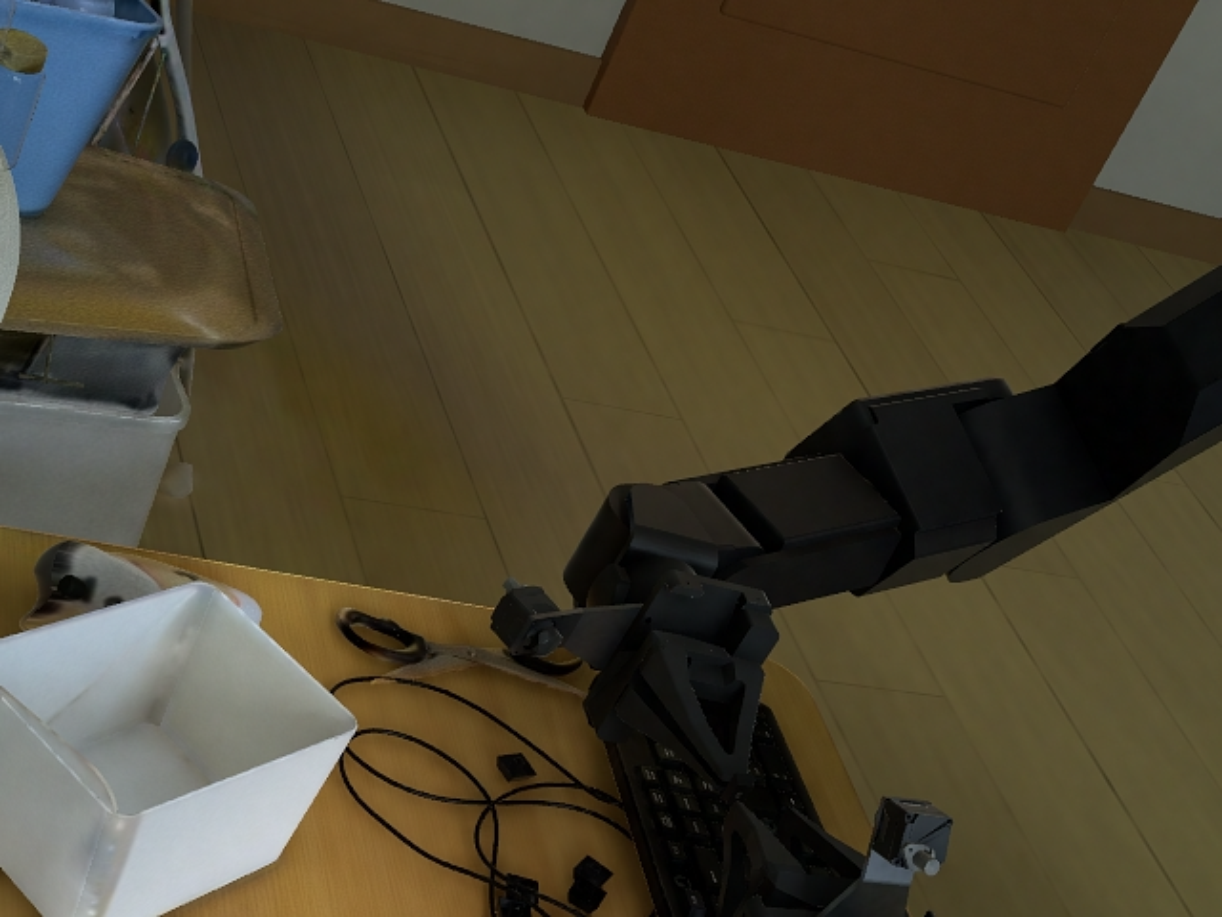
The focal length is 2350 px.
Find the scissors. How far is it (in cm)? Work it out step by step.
Location: (524, 663)
Edges: (346, 637), (572, 686)
Size in pixels = √((572 − 346)² + (686 − 637)²) = 231 px
Actual size ≈ 14.3 cm
Depth = focal length × actual size / size in pixels = 2350 × 14.3 / 231 = 145.5 cm
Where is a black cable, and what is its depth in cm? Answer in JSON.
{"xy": [610, 801], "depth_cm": 132.9}
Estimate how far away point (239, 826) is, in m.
1.131
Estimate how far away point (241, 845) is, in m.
1.147
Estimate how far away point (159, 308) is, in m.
1.895
